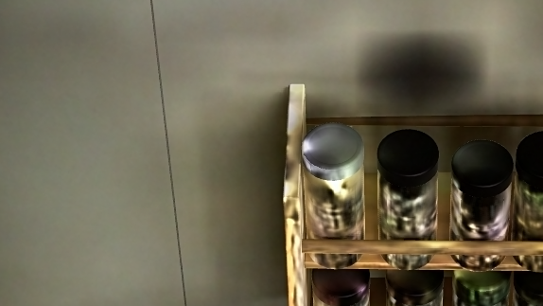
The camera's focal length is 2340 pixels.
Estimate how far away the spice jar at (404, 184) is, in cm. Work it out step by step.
Physical span ≈ 4.2 cm
Endpoints: (377, 184), (437, 184)
Span in pixels = 437 - 377 = 60 px
Depth = focal length · physical span / span in pixels = 2340 · 4.2 / 60 = 163.8 cm
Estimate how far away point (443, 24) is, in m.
1.607
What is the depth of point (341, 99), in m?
1.668
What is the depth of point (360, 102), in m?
1.671
